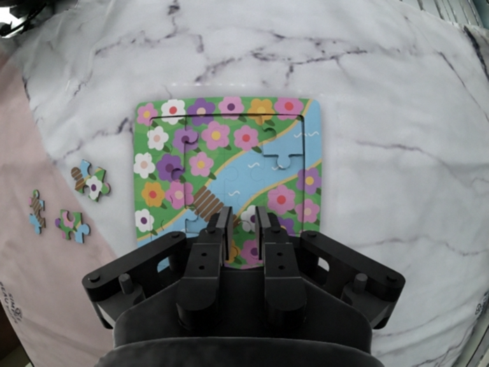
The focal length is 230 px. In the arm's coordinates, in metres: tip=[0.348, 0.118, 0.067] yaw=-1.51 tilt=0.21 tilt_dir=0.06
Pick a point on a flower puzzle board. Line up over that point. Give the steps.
Flower puzzle board: pixel (227, 142)
Spot straight below the gripper: (244, 218)
Error right in the picture ≈ -0.013 m
Error up in the picture ≈ 0.058 m
Picture right, in the arm's axes = (cos(yaw), sin(yaw)) = (cos(-1.51), sin(-1.51)) = (0.061, -0.998)
Picture up, in the arm's axes = (-sin(yaw), cos(yaw)) = (0.998, 0.061)
Move = error right × picture right + error up × picture up = -0.013 × (0.061, -0.998) + 0.058 × (0.998, 0.061) = (0.057, 0.017) m
New position = tip + move = (0.348, 0.118) + (0.057, 0.017) = (0.405, 0.135) m
Length of the move = √(0.057² + 0.017²) = 0.059 m
Lined up to begin with (within 0.02 m)? 0.059 ≥ 0.02, so no
